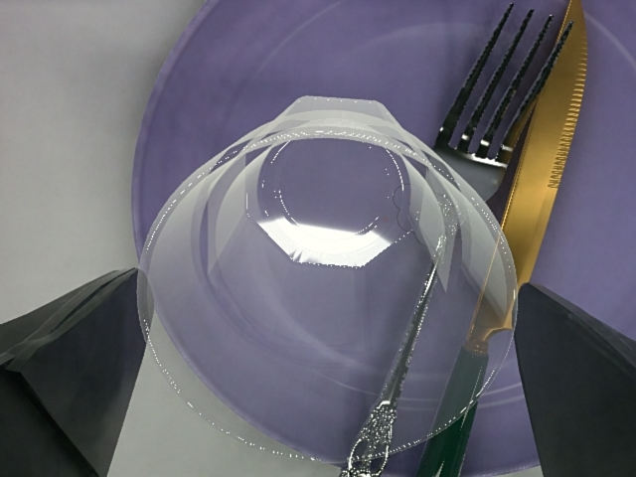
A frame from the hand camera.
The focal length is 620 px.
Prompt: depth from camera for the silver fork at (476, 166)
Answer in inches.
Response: 8.3 inches.

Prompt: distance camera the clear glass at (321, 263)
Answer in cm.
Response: 22.0 centimeters.

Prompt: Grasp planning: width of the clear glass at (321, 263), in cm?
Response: 8.3 centimeters.

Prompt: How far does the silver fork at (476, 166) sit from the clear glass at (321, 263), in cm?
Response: 6.3 centimeters.

